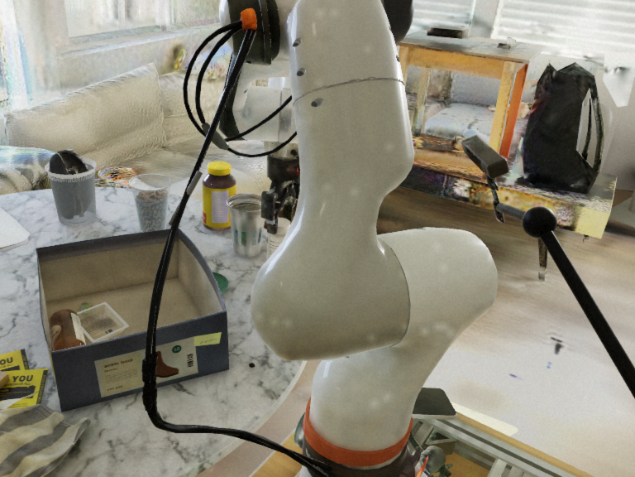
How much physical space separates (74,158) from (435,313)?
1106 millimetres

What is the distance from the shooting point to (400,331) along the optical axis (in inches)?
20.97

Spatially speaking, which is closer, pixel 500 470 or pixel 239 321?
pixel 500 470

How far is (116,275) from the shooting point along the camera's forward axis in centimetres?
111.3

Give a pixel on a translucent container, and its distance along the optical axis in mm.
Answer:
[77,204], 1315 mm

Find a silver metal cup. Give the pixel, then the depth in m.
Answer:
(242, 213), 1.219 m

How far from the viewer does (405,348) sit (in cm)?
56.5

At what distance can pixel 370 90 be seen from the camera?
51.8 cm

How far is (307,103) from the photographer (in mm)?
533

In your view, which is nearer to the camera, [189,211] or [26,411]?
[26,411]

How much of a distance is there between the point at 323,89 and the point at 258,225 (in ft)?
2.466

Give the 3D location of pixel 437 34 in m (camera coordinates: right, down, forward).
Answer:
(0.546, -0.929, 2.656)

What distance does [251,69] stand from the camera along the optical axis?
84.5cm

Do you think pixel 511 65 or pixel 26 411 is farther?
pixel 511 65

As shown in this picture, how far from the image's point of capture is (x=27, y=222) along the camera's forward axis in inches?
52.82

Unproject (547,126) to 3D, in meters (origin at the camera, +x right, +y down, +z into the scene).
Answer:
(0.986, -0.482, 2.539)

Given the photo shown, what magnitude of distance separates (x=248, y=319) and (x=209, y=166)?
0.422 m

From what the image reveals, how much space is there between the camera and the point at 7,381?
870mm

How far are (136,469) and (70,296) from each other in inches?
17.44

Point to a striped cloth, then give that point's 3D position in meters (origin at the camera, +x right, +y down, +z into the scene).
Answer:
(46, 438), at (-0.363, 0.268, 0.745)
